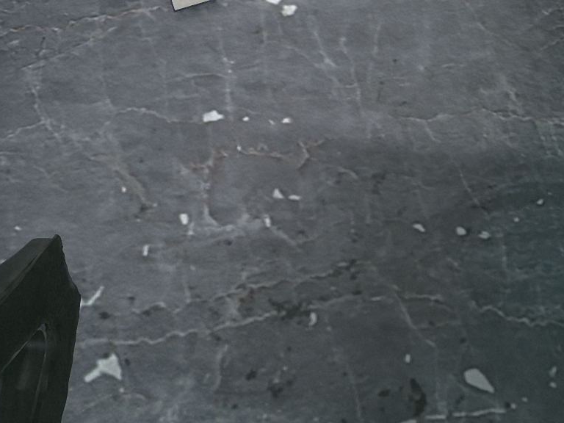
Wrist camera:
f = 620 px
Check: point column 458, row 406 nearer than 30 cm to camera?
yes
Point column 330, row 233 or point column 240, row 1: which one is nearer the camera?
point column 330, row 233
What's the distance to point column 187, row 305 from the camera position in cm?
19.6
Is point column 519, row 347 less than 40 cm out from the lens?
yes
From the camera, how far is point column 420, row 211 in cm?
20.2
